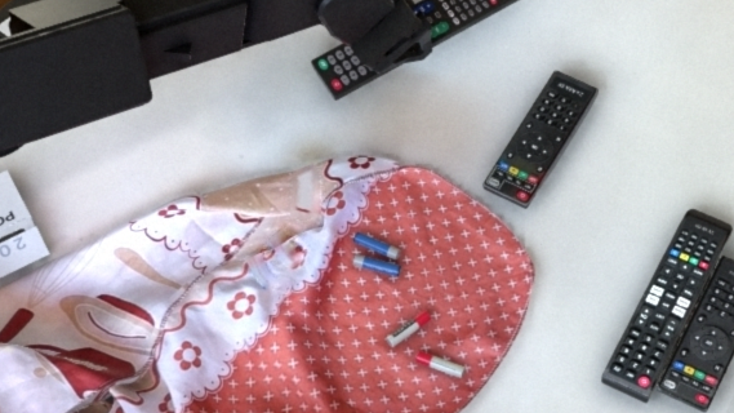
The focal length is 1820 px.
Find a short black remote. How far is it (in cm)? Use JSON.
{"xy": [551, 116], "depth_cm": 168.8}
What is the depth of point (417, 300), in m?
1.62
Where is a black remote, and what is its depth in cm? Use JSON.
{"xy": [653, 316], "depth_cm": 157.7}
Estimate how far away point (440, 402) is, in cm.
156.6
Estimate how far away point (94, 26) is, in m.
1.43
